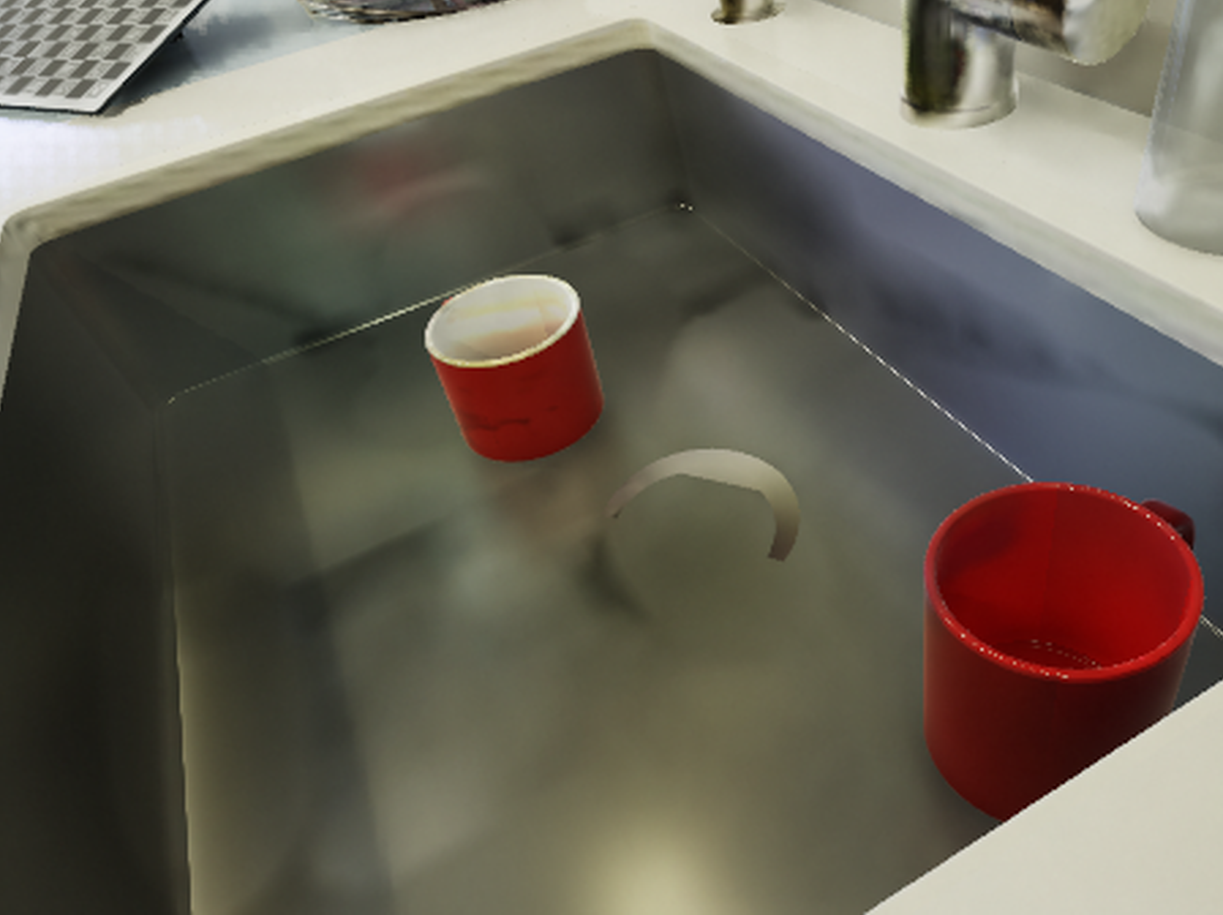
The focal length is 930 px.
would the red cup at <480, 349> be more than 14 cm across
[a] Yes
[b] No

[b] No

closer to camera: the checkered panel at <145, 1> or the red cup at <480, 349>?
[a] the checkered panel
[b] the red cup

[b] the red cup

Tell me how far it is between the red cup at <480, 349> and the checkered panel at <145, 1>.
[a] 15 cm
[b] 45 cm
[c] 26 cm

[b] 45 cm

